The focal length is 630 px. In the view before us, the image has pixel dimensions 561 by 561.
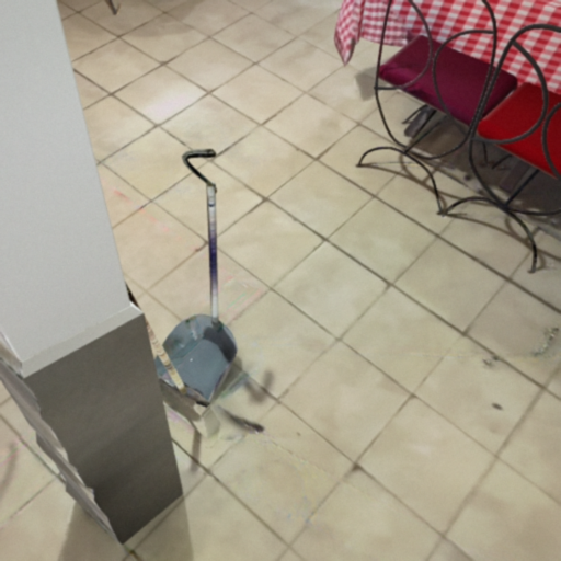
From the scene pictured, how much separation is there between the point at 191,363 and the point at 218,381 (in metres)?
0.128

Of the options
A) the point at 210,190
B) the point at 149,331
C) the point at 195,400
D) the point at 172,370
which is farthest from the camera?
the point at 195,400

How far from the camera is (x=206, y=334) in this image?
79.81 inches

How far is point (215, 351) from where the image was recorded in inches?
79.00

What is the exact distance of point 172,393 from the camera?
181.2cm

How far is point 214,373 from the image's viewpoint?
1.960 m

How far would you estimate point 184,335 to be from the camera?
2.007 meters

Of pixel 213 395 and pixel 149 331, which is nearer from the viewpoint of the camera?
pixel 149 331

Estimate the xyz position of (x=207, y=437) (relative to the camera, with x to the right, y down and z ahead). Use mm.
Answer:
(-211, 456, 1834)

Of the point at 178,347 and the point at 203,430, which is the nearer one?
the point at 203,430

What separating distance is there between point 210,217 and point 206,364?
1.908ft

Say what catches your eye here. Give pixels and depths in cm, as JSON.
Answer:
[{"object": "broom", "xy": [179, 402], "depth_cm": 181.7}, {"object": "long-handled dustpan", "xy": [201, 344], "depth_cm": 201.8}]

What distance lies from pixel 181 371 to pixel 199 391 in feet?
0.297

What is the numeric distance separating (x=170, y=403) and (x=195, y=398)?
127mm

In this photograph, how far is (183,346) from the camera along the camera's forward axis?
201.0 centimetres

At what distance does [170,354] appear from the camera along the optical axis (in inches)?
78.19

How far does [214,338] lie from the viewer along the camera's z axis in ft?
6.613

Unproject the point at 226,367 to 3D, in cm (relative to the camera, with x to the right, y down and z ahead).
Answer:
(-16.9, 27.2, 197.4)
